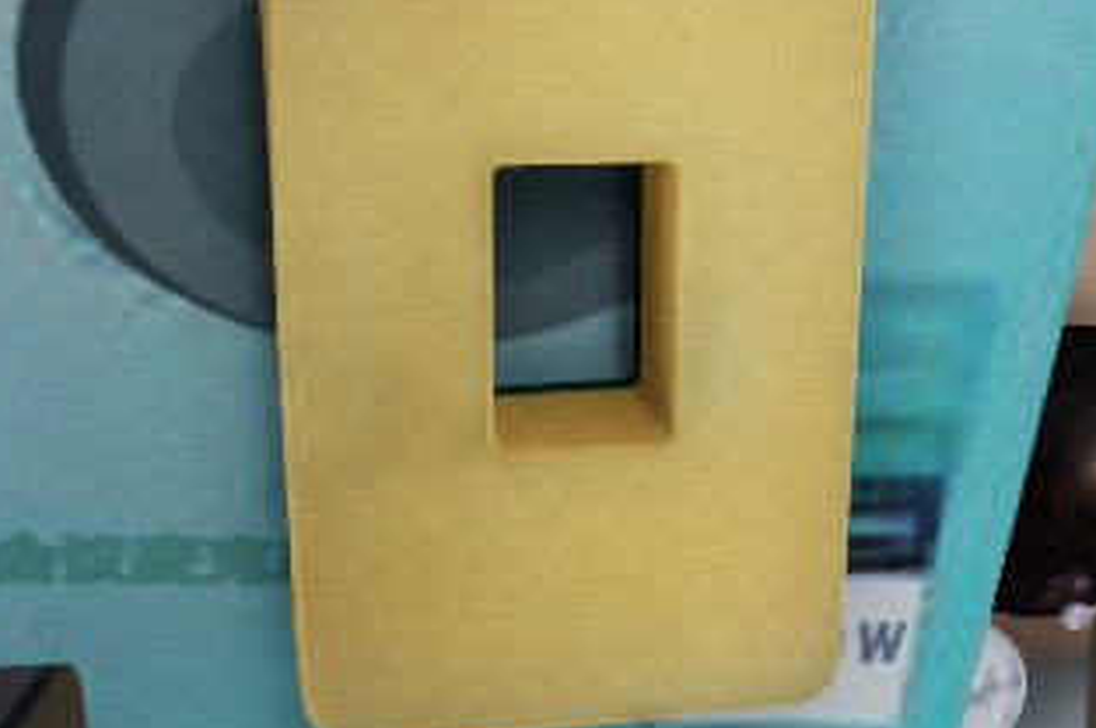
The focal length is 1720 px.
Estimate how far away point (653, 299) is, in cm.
20.7
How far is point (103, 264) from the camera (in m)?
0.20
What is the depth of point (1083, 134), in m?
0.22
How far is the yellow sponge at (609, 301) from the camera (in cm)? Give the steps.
Physical size ≈ 6.6 cm
Edges: (276, 301), (861, 301)
Apparent size = 861 − 276 = 585 px
Depth = focal length × physical size ÷ apparent size = 1720 × 6.6 ÷ 585 = 19.4 cm
